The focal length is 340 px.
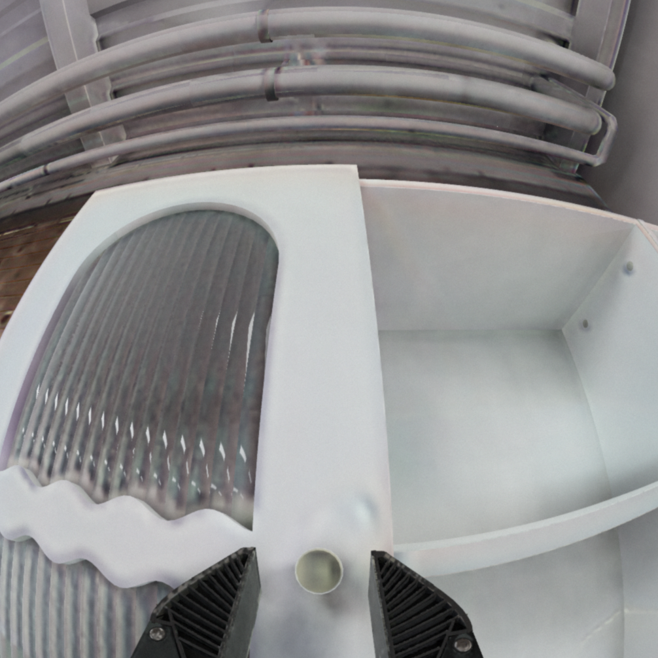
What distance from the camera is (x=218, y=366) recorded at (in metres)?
0.191

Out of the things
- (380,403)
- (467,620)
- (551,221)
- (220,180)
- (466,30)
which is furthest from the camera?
(466,30)

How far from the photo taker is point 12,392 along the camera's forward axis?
0.165 meters

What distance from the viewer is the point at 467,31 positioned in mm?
552

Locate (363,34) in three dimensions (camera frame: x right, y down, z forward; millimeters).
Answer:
(81, -699, 598)

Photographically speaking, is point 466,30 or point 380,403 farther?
point 466,30

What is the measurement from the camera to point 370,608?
0.310 feet

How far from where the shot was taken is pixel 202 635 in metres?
0.063

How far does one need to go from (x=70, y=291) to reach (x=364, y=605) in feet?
0.973

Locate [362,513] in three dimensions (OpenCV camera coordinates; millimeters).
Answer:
(15, 82, 137)

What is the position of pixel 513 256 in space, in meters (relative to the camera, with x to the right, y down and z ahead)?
(0.236, -0.092, 0.387)

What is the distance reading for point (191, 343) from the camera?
0.200 metres

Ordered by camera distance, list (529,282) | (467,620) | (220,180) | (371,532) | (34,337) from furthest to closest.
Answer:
(529,282) → (220,180) → (34,337) → (371,532) → (467,620)

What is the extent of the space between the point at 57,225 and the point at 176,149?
527 millimetres

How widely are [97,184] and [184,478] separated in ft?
4.267

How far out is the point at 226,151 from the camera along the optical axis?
1.041 meters

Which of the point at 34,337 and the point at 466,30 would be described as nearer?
the point at 34,337

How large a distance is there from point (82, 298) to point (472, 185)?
3.320ft

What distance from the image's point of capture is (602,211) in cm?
32.4

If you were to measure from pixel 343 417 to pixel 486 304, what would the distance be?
0.383m

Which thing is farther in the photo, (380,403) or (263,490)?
(380,403)

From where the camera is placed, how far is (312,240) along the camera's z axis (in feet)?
0.796

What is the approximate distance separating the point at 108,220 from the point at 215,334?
0.193m
